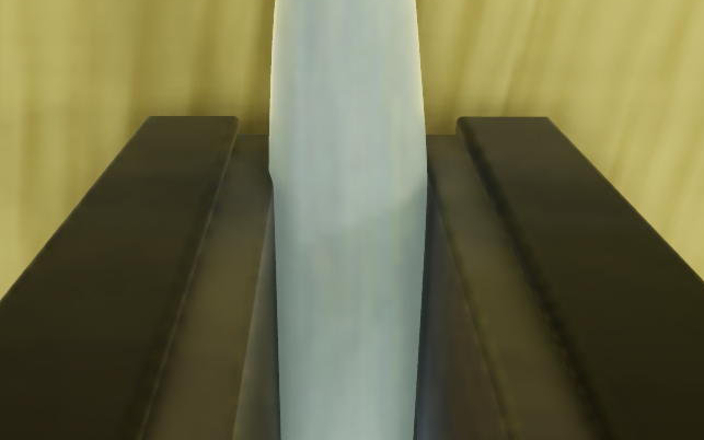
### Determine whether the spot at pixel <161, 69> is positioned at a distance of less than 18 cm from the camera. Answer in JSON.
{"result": true}

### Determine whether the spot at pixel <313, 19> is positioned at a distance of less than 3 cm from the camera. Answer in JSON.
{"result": false}

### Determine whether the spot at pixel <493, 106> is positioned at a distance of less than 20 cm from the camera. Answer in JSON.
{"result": true}

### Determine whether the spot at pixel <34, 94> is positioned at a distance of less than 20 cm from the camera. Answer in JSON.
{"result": true}

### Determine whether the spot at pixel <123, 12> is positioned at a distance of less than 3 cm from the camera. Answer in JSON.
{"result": false}

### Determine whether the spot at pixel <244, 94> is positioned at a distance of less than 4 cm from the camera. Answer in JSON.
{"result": false}

